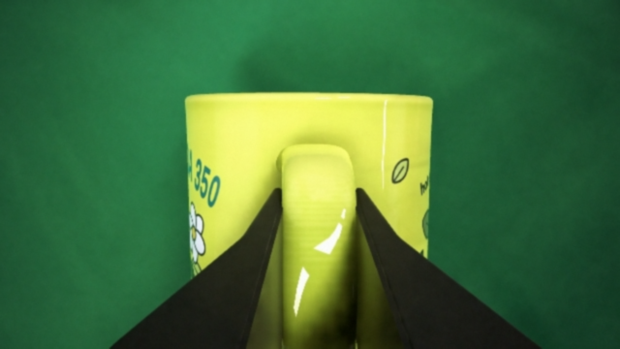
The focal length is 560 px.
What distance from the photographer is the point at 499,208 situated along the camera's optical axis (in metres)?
0.262

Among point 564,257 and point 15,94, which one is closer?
point 15,94

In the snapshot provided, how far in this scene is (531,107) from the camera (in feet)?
0.830

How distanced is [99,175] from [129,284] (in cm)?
5.4

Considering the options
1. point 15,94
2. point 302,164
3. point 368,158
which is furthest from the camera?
point 15,94

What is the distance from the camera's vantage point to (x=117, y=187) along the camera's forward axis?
0.256 m

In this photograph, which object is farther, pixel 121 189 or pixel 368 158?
pixel 121 189

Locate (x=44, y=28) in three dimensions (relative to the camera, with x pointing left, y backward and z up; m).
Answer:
(0.115, -0.242, 0.063)

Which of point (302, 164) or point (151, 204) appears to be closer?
point (302, 164)

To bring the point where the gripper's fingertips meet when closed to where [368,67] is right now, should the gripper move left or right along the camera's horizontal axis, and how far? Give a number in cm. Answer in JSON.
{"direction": "right", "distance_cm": 2.3}

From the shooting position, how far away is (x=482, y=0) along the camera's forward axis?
0.243 metres

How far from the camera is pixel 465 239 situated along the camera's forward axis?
264 mm

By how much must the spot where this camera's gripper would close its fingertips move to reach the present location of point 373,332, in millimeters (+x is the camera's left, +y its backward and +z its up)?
(-9, 36, -21)

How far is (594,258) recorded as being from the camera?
26.7 centimetres

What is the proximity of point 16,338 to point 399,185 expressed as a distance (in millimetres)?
208

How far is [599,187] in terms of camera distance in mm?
261

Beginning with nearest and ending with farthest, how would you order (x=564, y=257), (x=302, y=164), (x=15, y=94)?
1. (x=302, y=164)
2. (x=15, y=94)
3. (x=564, y=257)

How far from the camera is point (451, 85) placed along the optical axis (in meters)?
0.249

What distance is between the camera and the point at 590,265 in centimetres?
26.7

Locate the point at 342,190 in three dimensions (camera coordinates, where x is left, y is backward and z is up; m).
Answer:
(-0.007, -0.128, -0.004)

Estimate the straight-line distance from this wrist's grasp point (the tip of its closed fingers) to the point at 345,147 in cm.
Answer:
2.5

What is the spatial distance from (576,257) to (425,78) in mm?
114

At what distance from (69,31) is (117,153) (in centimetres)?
5.6

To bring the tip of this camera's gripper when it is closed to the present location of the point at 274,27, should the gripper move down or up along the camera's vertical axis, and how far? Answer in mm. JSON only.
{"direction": "up", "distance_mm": 73}

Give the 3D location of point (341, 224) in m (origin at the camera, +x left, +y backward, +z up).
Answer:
(-0.007, -0.125, -0.011)

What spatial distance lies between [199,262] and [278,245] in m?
0.070

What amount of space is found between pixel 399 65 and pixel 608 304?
0.155 meters
